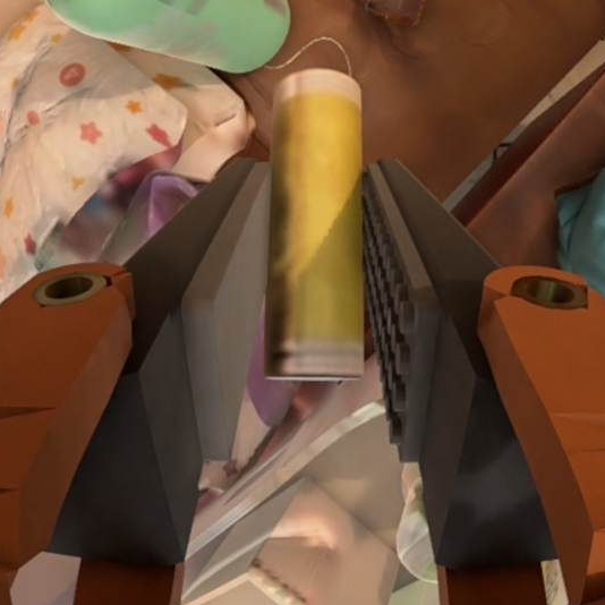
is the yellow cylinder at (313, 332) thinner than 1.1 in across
yes
